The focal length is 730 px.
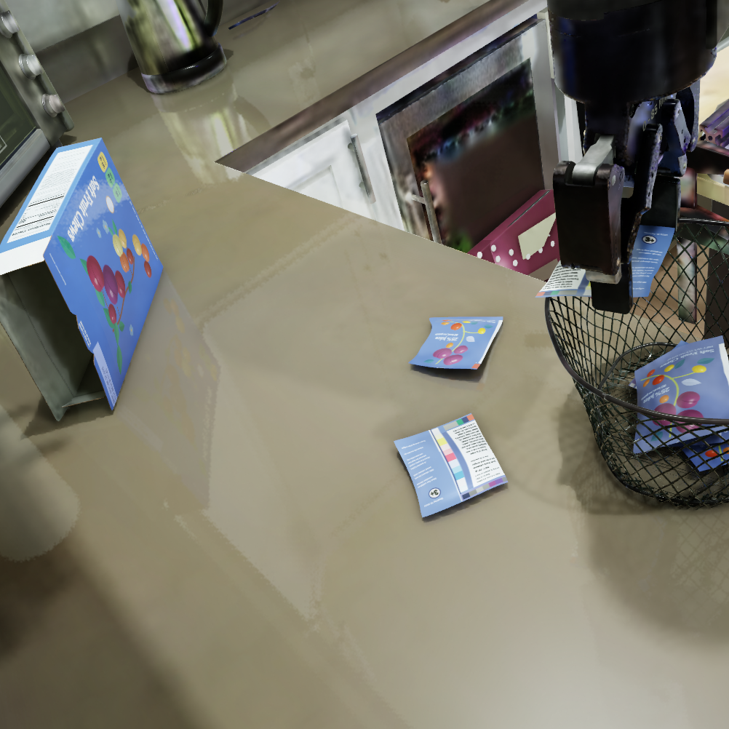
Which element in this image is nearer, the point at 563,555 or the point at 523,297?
the point at 563,555

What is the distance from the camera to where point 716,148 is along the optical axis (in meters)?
0.731

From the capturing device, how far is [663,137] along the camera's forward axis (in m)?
0.385

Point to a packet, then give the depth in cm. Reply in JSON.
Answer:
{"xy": [454, 470], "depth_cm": 53.1}

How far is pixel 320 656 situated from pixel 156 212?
2.397ft

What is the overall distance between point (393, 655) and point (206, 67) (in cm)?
123.8

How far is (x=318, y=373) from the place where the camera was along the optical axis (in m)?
0.666

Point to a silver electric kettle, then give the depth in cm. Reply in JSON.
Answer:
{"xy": [155, 24], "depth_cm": 132.0}

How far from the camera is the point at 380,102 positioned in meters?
1.300

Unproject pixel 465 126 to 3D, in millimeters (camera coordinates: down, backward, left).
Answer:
(-479, -1467, -203)

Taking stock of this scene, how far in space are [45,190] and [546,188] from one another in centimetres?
126.7

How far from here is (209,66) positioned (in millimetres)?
1391

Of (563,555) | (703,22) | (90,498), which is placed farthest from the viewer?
(90,498)

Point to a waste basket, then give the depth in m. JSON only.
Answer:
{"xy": [690, 420], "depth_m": 0.383}

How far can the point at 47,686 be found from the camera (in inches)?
19.44

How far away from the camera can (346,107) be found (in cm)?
121.5

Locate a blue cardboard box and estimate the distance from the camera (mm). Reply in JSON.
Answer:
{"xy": [107, 276], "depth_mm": 716}

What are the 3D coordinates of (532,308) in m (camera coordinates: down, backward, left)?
(-0.050, -0.657, -0.151)

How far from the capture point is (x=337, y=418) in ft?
2.019

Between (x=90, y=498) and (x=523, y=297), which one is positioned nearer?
(x=90, y=498)

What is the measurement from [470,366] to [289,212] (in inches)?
16.04
